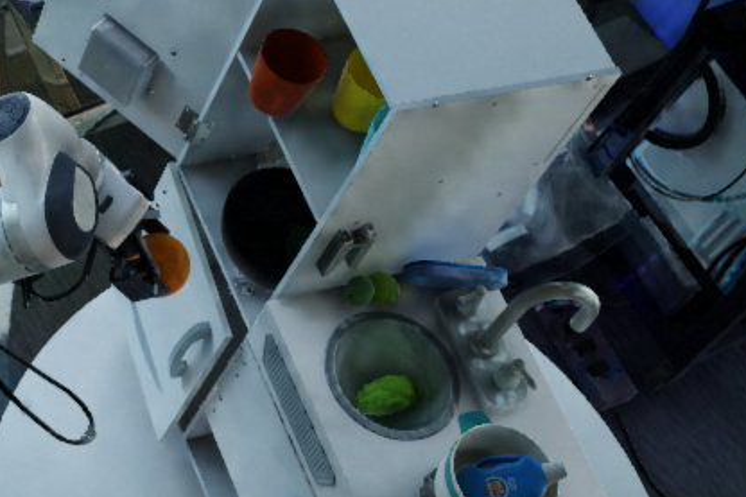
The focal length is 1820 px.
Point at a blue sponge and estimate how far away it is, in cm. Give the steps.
Location: (499, 279)
Edge pixels: (402, 270), (507, 281)
Apparent span = sqrt((507 - 402)^2 + (281 - 270)^2) = 106 px
Actual span: about 12.3 cm
Depth = focal length * actual span / apparent span = 1820 * 12.3 / 106 = 211.2 cm
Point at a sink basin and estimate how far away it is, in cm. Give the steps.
Location: (427, 359)
Edge pixels: (340, 324), (444, 428)
Apparent span = sqrt((444 - 340)^2 + (428 - 324)^2) = 147 px
Actual span: about 16.6 cm
Depth = focal length * actual span / apparent span = 1820 * 16.6 / 147 = 205.5 cm
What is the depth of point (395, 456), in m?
2.033
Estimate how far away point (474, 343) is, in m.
2.118
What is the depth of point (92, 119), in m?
3.489
